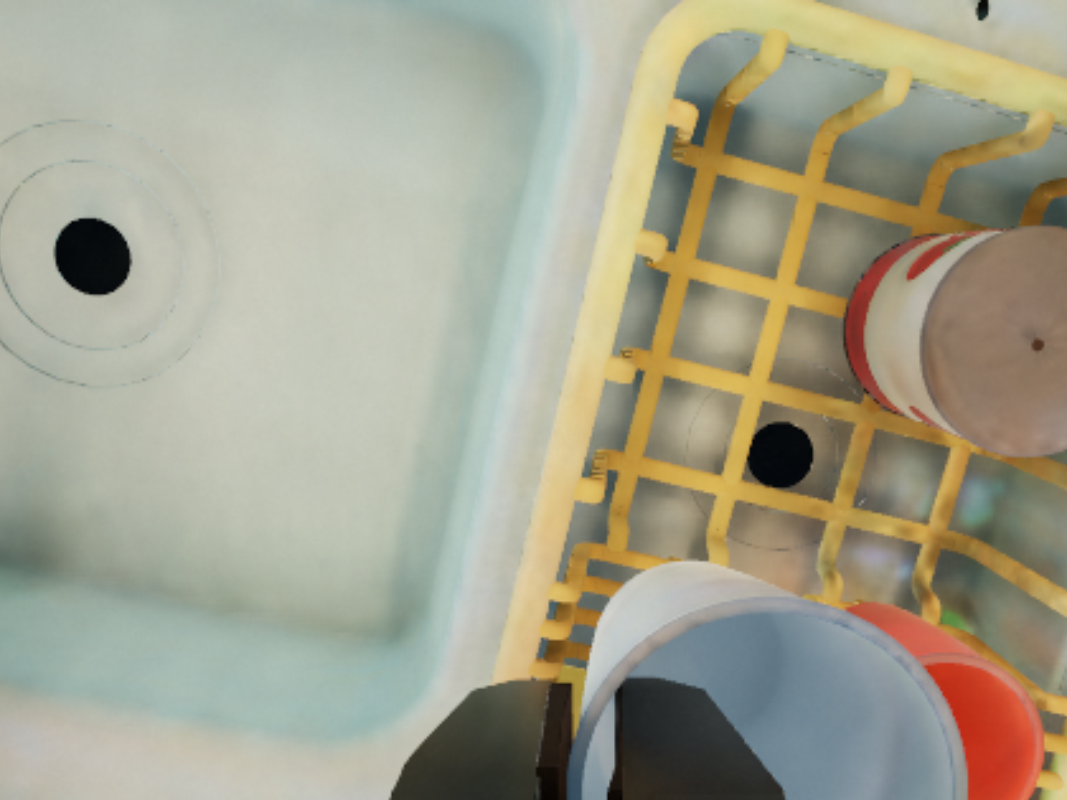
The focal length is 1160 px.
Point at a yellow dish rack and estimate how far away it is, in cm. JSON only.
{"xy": [964, 74], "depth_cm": 22.4}
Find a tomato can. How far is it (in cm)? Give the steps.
Position in the image: (1020, 323)
Opposite edges: (994, 228), (994, 451)
Span in pixels = 451 - 228 = 223 px
Physical span ~ 4.3 cm
Distance = focal length * physical span / span in pixels = 1160 * 4.3 / 223 = 22.4 cm
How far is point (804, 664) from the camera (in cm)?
20.3
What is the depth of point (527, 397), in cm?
23.4
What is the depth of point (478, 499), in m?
0.239
